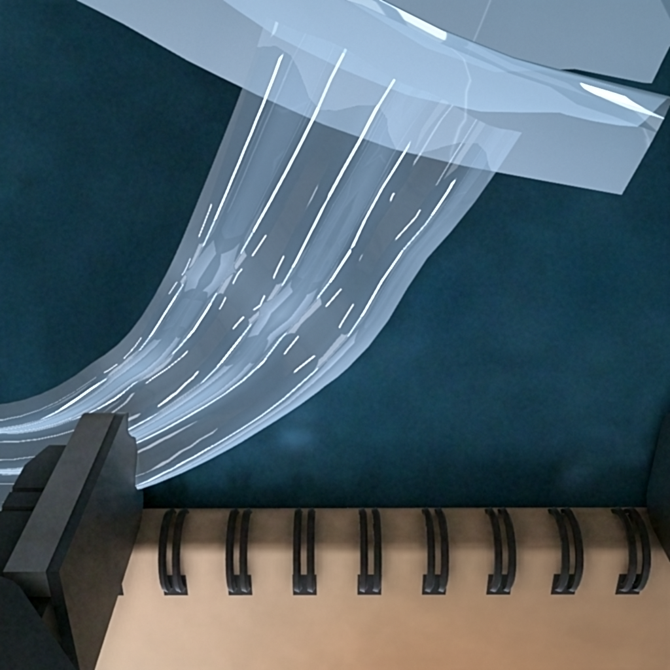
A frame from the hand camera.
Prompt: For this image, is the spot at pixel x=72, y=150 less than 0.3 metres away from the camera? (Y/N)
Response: Y

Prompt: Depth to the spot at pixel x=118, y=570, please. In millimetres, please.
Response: 121 millimetres

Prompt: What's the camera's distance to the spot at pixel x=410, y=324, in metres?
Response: 0.124 metres

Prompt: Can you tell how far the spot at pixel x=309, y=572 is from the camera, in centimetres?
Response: 12.9 centimetres

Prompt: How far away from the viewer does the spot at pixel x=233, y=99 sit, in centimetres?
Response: 10.9 centimetres

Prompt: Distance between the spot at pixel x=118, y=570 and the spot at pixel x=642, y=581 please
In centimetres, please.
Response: 8.3 centimetres

